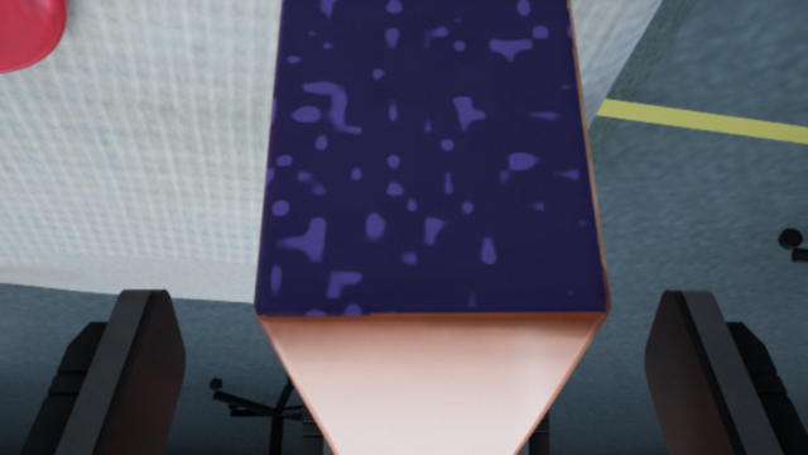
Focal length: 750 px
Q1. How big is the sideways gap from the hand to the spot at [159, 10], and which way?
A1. Left by 9.3 centimetres

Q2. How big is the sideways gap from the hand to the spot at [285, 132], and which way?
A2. Left by 2.2 centimetres

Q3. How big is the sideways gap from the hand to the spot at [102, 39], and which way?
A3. Left by 12.0 centimetres

